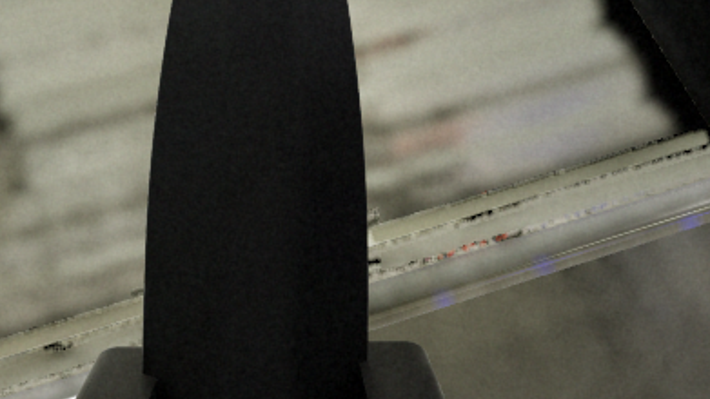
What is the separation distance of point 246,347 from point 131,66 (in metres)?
0.12

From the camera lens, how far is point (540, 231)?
0.515 ft

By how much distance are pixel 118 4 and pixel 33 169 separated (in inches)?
1.69

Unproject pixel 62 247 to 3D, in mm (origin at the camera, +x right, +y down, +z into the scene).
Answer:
(-56, 9, 168)

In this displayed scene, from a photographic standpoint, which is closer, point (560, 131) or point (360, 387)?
point (360, 387)

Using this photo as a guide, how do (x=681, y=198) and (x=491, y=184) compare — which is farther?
(x=491, y=184)

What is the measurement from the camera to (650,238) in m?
0.16

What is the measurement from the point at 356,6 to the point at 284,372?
13.7 cm

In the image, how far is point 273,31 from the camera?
0.09m

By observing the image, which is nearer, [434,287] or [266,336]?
[266,336]

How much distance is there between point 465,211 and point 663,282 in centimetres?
8.3

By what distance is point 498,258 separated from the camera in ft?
0.50

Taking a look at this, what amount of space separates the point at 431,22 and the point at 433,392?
0.14m

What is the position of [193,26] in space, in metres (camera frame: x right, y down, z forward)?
(-0.017, -0.019, 0.096)

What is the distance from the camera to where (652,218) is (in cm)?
16.0

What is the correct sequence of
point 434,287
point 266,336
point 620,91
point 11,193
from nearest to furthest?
1. point 266,336
2. point 434,287
3. point 11,193
4. point 620,91

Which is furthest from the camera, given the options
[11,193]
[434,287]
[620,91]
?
[620,91]

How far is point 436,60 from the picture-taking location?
0.637 feet

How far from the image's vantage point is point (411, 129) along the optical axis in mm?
186

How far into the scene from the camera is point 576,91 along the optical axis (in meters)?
0.19

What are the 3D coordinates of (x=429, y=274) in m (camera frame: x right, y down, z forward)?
(0.012, 0.012, 0.151)

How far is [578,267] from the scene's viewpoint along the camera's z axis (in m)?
0.23

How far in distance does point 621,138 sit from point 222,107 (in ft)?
0.40
